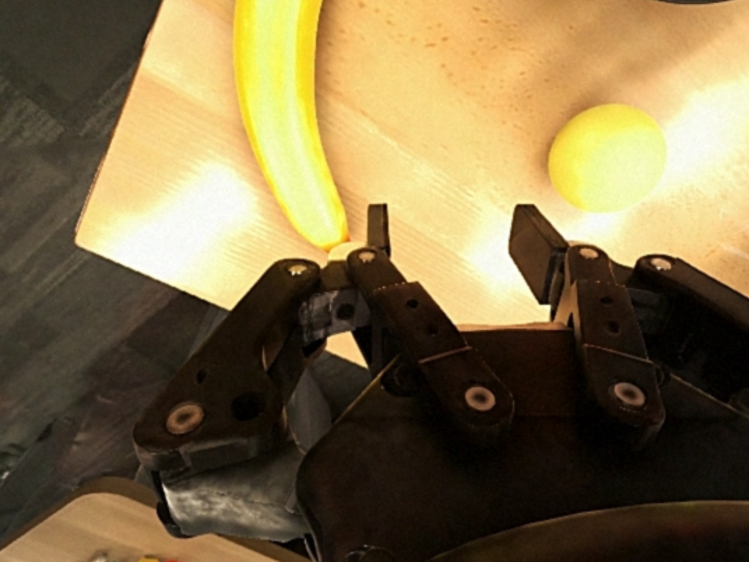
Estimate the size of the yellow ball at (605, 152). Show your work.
Actual size ≈ 5.6 cm
Edges: (591, 108), (624, 209)
Apparent size = √((624 - 591)² + (209 - 108)²) = 106 px
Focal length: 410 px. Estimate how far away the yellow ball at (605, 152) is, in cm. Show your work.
Distance = focal length · actual size / apparent size = 410 · 5.6 / 106 = 21.7 cm
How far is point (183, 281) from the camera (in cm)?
27.7
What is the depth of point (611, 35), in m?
0.23
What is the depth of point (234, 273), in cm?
27.7
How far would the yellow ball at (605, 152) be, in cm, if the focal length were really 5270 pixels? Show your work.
Distance = focal length · actual size / apparent size = 5270 · 5.6 / 106 = 278.4 cm
